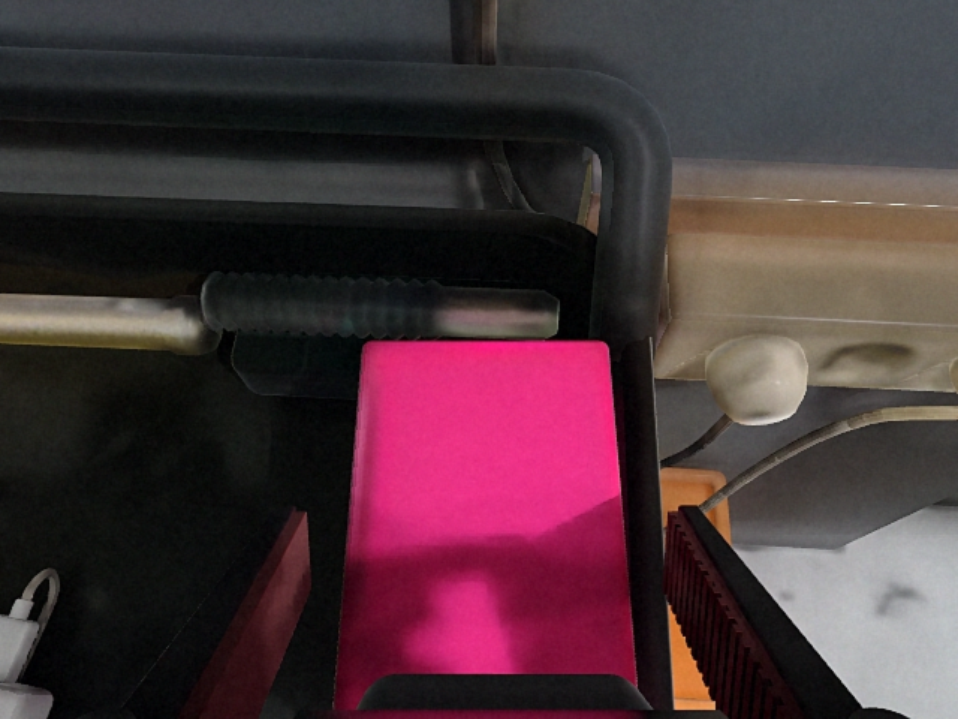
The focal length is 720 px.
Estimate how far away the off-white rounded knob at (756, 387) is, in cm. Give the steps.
Physical size ~ 3.7 cm
Edges: (756, 335), (756, 425)
Size in the image = 425 - 335 = 90 px
Depth = focal length * physical size / size in the image = 720 * 3.7 / 90 = 29.6 cm
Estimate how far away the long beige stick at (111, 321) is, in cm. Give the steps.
Physical size ~ 1.9 cm
Edges: (111, 296), (111, 347)
Size in the image = 347 - 296 = 51 px
Depth = focal length * physical size / size in the image = 720 * 1.9 / 51 = 26.8 cm
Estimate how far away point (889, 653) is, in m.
0.805
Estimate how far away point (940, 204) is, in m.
0.264
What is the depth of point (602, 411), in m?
0.200
